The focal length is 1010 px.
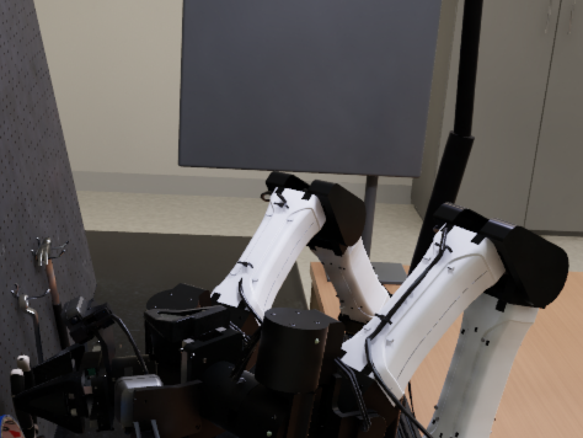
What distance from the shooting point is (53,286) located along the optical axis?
1447mm

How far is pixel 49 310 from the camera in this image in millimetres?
1460

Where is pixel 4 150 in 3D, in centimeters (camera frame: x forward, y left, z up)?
(134.7, 38.4, 9.1)

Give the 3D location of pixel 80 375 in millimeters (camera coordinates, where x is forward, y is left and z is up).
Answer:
(1059, 224, -167)

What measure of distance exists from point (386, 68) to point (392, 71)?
14 millimetres

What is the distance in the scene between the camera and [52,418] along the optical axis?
3.533 ft

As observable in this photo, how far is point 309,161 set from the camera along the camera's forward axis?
6.517 ft

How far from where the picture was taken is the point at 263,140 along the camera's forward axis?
6.455ft

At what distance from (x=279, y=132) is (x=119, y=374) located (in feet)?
3.132

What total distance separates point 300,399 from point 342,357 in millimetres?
96

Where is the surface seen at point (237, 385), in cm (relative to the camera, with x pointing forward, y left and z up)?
(89.5, 4.8, -14.9)

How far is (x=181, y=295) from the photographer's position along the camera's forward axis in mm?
1079

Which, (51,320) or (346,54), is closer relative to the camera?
(51,320)

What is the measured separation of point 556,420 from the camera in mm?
1556

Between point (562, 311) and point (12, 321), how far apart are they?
115.0 centimetres

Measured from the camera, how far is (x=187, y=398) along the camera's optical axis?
2.949 ft

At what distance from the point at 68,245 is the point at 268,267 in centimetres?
59.9

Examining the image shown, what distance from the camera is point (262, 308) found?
1.179m

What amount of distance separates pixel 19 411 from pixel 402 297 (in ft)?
1.465
